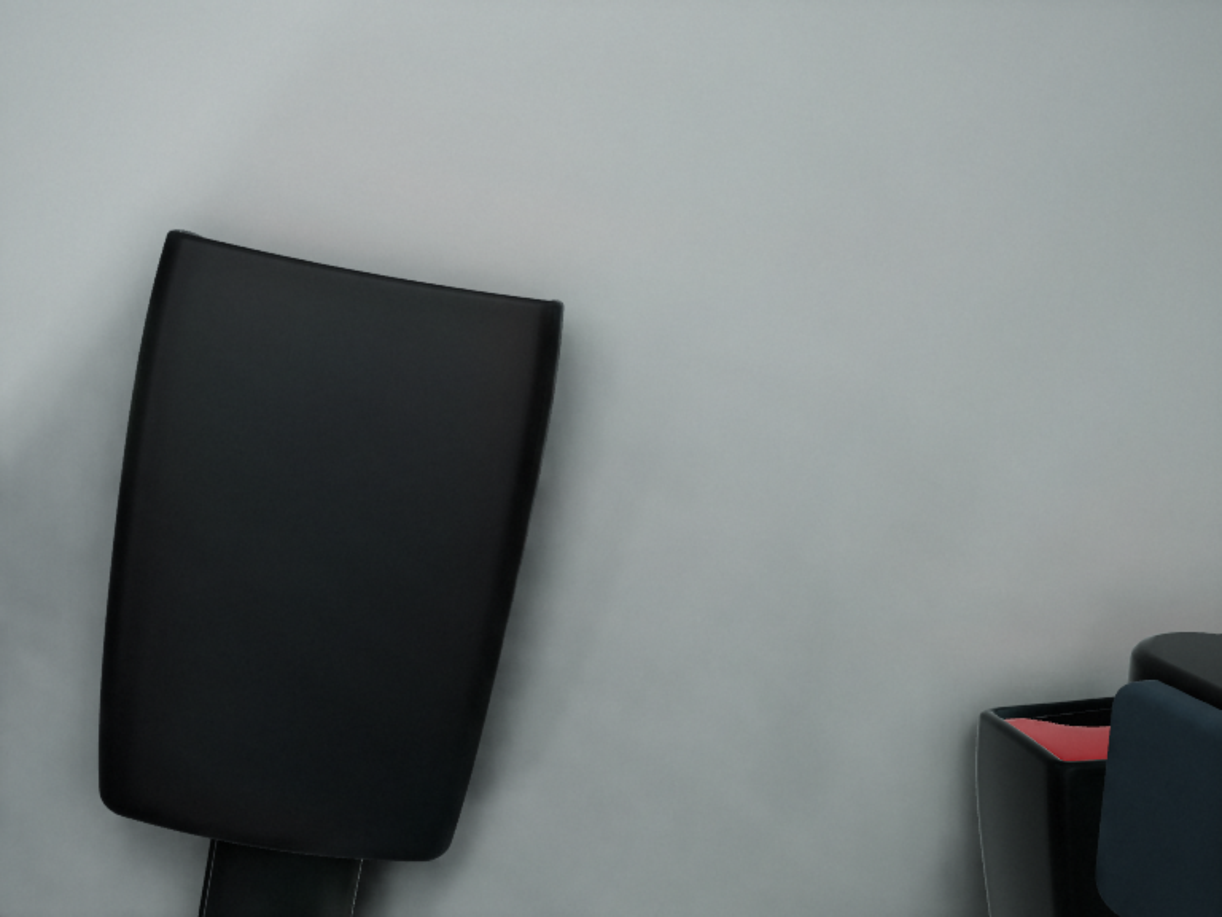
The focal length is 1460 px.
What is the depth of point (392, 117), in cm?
20.6
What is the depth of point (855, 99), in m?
0.212
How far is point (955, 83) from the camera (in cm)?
21.3
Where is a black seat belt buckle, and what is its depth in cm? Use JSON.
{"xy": [336, 721], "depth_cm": 17.8}
